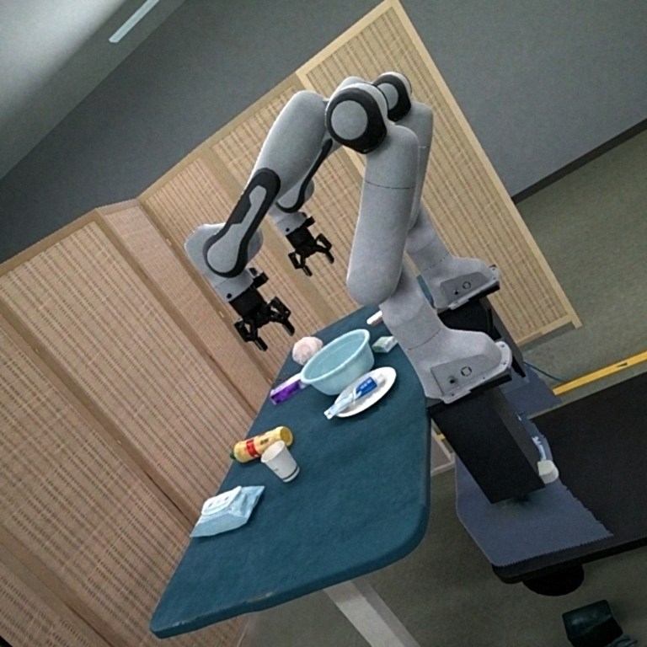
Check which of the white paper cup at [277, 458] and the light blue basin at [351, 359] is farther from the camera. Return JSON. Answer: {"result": "light blue basin"}
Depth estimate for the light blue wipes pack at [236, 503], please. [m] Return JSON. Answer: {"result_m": 1.36}
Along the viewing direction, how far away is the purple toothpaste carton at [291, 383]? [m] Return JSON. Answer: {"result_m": 1.88}
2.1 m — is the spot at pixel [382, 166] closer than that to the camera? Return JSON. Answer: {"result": true}
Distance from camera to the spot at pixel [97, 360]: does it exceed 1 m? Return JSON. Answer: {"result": true}
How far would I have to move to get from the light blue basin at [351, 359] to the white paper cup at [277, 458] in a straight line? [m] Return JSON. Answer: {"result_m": 0.38}
